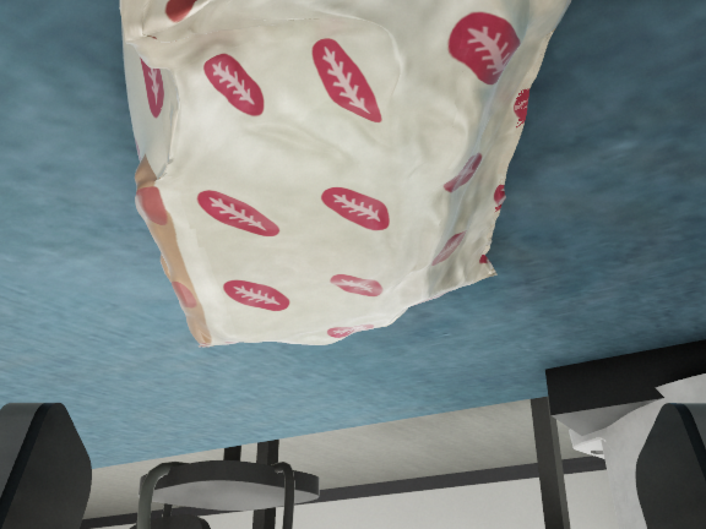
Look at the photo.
the depth at the point at (117, 127)?
(A) 17.2 centimeters
(B) 5.0 centimeters
(C) 2.7 centimeters
(D) 9.2 centimeters
=> A
Tell me the distance from the viewpoint to the point at (347, 214).
(A) 11.2 centimeters
(B) 15.9 centimeters
=> B
Looking at this photo, what's the depth of the point at (515, 126)?
(A) 24.0 centimeters
(B) 47.5 centimeters
(C) 17.1 centimeters
(D) 33.8 centimeters
=> C
Estimate the depth separation of the point at (120, 49) relative to the point at (427, 86).
(A) 2.4 centimeters
(B) 10.5 centimeters
(C) 5.0 centimeters
(D) 22.2 centimeters
=> A
Can you estimate how far the point at (120, 49) is from the point at (347, 214)?
(A) 5.8 centimeters
(B) 2.9 centimeters
=> A
